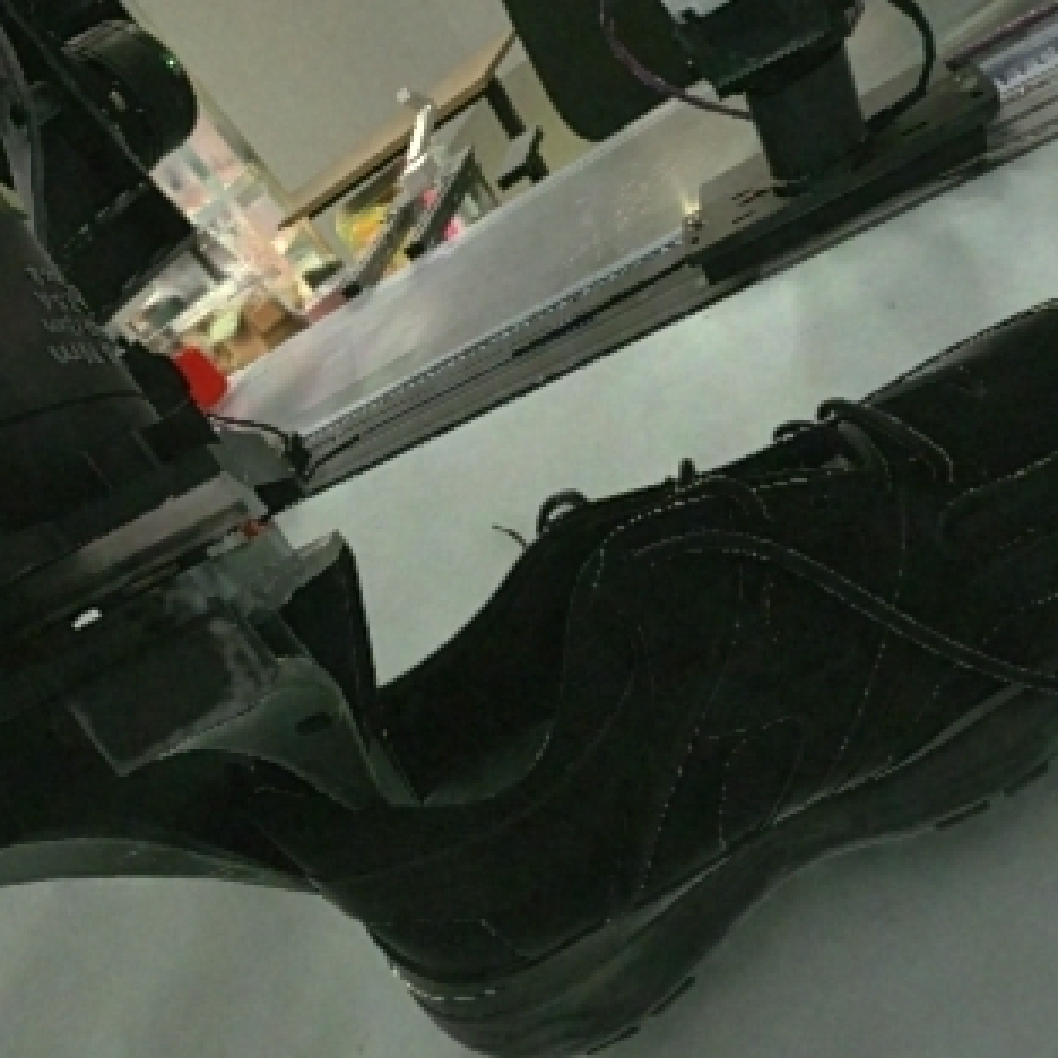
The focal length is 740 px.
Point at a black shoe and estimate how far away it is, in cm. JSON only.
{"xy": [669, 713], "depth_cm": 16.3}
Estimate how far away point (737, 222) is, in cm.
49.7
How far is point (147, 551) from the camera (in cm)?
8.7
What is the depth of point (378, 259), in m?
1.13
